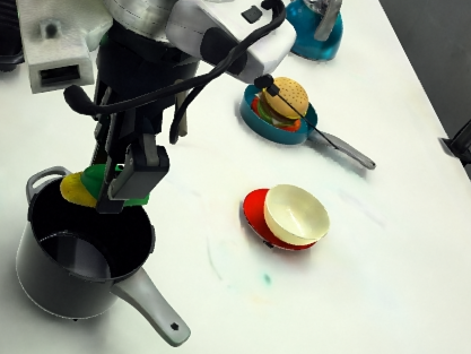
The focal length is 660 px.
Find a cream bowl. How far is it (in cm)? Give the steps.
Location: (312, 223)
Endpoints: (269, 190), (318, 239)
Apparent size = √((318 − 269)² + (239 − 190)²) = 69 px
Physical size ≈ 8.1 cm
Distance = focal length × physical size ÷ apparent size = 660 × 8.1 ÷ 69 = 77.5 cm
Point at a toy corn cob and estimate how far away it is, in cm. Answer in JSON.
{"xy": [86, 193], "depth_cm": 54.3}
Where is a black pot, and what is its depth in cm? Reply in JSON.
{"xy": [75, 238], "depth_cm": 67.5}
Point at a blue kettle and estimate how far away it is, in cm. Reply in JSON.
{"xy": [326, 32], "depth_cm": 110.0}
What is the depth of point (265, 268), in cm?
74.1
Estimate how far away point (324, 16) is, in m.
1.088
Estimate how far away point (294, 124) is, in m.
0.950
